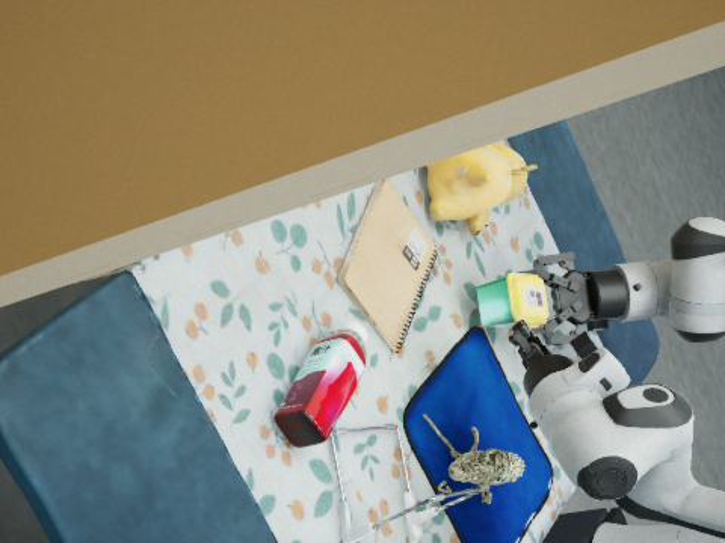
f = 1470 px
<question>Along the viewing direction, how far away is the box near (494, 309)?
A. 4.21 metres
B. 2.14 metres
C. 1.08 metres
D. 8.31 metres</question>
<answer>B</answer>
<question>Where along the depth axis is the yellow plush toy near (493, 175), counting from the camera?
A. 1.25 metres
B. 2.15 metres
C. 3.67 metres
D. 6.28 metres</question>
<answer>B</answer>
<question>the depth at the brown spiral notebook near (393, 246)?
A. 1.05 metres
B. 2.07 metres
C. 7.97 metres
D. 4.06 metres</question>
<answer>B</answer>
<question>At what distance from the camera does the metal rack near (414, 534) appear?
A. 2.80 metres
B. 4.02 metres
C. 1.96 metres
D. 1.36 metres</question>
<answer>C</answer>
<question>what depth is point (317, 83) at
A. 0.53 metres
B. 0.94 metres</question>
<answer>B</answer>
<question>Depth estimate for the red juice bottle near (327, 365), please.
A. 0.89 metres
B. 1.82 metres
C. 0.43 metres</question>
<answer>B</answer>
